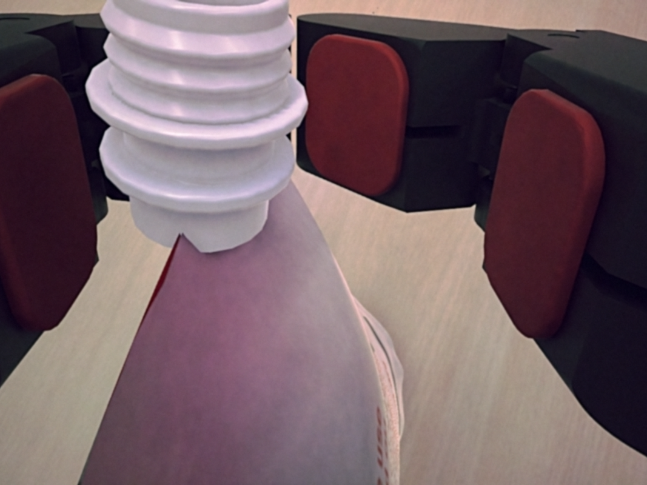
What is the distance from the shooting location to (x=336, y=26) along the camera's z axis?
0.392 ft

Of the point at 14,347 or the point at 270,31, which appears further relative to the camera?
the point at 14,347

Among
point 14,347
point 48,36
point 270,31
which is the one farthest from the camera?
point 48,36

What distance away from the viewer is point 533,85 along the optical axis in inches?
3.22

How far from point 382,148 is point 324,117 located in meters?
0.019

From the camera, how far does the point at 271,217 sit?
0.072 meters

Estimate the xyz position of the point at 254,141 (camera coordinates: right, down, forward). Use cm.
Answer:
(-0.6, -0.9, 4.9)

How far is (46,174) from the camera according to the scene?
7.6cm

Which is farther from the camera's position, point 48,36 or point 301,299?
point 48,36

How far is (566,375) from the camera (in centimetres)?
7.3

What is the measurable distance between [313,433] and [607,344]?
1.55 inches

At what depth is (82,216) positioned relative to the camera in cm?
8.8

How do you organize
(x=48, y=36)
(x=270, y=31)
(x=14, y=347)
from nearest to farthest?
(x=270, y=31) → (x=14, y=347) → (x=48, y=36)

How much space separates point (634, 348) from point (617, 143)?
0.024 metres

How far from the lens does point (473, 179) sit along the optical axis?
0.123m

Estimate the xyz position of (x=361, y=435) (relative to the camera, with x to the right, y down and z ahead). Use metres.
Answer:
(0.006, 0.029, 0.081)

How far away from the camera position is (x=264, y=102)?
51mm

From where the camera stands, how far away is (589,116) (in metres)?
0.066

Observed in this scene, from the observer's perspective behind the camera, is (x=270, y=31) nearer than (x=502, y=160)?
Yes

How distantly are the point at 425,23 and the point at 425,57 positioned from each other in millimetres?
28

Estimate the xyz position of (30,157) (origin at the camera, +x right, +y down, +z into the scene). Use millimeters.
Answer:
(-39, -11, 71)

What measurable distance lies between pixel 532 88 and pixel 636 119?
25mm
